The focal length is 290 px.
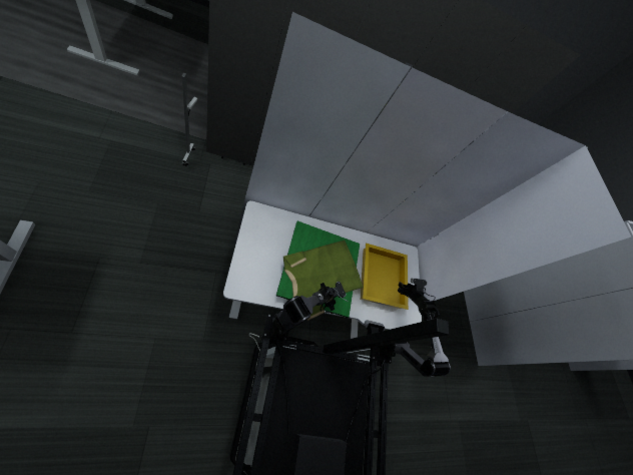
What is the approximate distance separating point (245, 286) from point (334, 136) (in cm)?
87.0

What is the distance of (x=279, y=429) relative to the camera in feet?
4.389

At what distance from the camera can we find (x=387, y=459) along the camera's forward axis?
211.8 centimetres

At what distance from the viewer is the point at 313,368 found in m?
1.498

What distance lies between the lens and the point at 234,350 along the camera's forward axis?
6.811 feet

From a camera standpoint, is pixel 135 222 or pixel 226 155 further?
pixel 226 155

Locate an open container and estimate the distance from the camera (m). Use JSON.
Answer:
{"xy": [380, 286], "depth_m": 1.817}

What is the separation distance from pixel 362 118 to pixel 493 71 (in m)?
1.193

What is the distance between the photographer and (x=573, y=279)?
210.2 cm

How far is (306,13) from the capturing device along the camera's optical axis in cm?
158.7

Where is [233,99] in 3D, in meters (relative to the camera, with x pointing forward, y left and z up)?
(2.117, 0.598, 0.994)

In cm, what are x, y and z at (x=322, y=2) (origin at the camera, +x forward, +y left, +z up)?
(153.6, -2.8, 122.9)

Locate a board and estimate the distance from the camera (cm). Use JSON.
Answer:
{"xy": [301, 238], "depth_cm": 168.8}

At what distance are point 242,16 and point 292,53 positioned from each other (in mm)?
968

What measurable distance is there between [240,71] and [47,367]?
214.6 centimetres

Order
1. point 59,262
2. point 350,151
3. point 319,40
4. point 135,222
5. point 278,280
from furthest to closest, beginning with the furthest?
point 135,222 → point 59,262 → point 278,280 → point 350,151 → point 319,40

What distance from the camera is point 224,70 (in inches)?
75.79

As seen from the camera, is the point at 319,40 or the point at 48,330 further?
the point at 48,330

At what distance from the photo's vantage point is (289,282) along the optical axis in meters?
1.554
